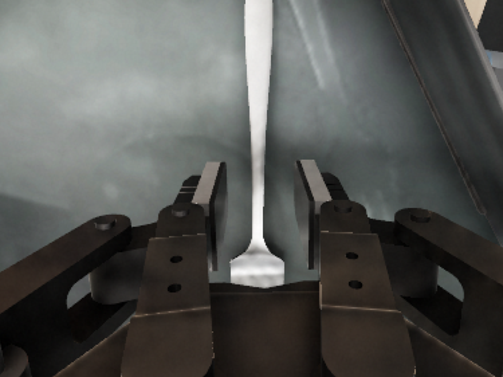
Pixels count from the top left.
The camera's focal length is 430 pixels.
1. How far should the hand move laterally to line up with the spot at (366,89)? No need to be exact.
Right by 0.04 m.
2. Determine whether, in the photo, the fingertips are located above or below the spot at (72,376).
Above.
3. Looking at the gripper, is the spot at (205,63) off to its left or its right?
Left.
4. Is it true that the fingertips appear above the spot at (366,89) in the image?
No.
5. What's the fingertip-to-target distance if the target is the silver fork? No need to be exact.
0.05 m.
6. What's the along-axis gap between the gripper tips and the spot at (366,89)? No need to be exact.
0.04 m.
